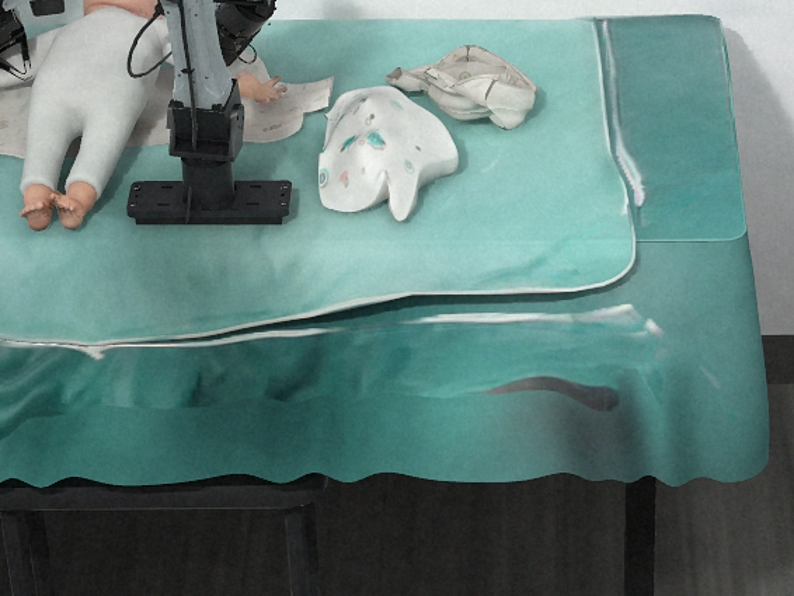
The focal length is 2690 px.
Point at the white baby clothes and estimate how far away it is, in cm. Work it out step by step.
Pixel: (387, 139)
Endpoints: (324, 141), (458, 164)
Size in pixels = √((458 − 324)² + (164 − 141)²) = 136 px
Physical size ≈ 17.2 cm
Distance = focal length × physical size ÷ size in pixels = 2690 × 17.2 ÷ 136 = 340.2 cm
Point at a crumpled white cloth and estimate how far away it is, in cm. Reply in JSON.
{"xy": [463, 86], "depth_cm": 349.8}
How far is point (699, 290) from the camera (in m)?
3.31
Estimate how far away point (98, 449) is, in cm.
317.4
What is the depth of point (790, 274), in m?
4.08
